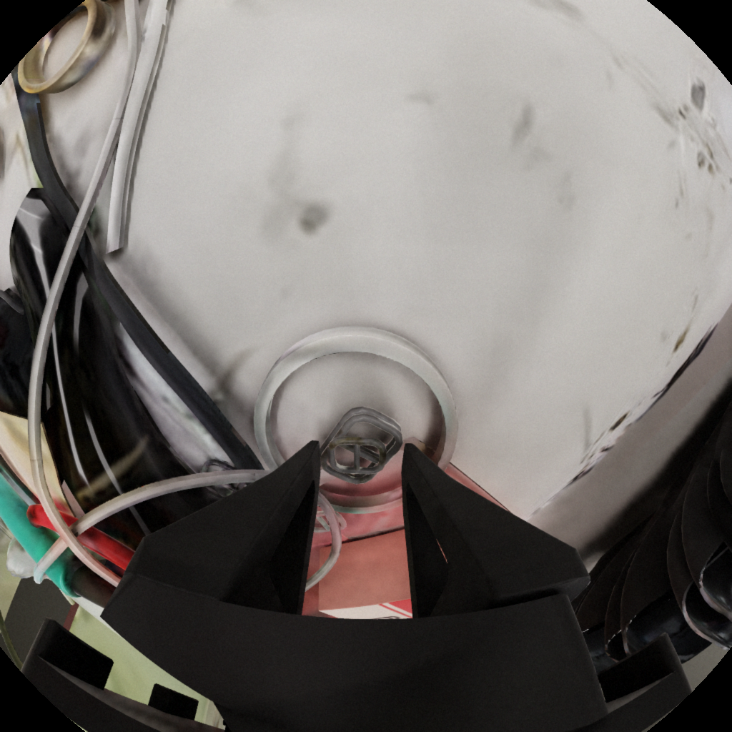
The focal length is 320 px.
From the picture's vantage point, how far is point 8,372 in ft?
0.218

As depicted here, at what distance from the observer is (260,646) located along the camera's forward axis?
0.027 meters

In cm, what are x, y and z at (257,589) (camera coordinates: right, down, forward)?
(-1.9, 4.0, 4.5)

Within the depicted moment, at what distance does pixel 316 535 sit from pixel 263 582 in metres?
0.138

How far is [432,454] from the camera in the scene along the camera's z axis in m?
0.130

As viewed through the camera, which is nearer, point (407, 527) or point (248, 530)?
point (248, 530)

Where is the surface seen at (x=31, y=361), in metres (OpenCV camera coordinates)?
(-0.126, -0.002, 0.071)

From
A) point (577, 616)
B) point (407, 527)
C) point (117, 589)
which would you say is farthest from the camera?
point (577, 616)

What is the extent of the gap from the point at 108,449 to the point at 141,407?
0.093 feet

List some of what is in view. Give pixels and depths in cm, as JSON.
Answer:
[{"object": "small buckle", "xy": [363, 416], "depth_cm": 11.0}, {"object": "white cord", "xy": [61, 542], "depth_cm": 5.8}, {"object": "white tape roll", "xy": [378, 344], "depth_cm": 9.3}]

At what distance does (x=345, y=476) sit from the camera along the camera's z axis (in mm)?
127

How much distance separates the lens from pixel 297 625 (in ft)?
0.100

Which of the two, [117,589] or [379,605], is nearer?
[117,589]

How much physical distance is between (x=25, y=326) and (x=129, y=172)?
73 mm

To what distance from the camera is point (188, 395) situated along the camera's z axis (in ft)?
0.310

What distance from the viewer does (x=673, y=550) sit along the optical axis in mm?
98

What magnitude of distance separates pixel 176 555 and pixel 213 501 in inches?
5.20

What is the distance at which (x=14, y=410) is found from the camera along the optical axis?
0.068 m
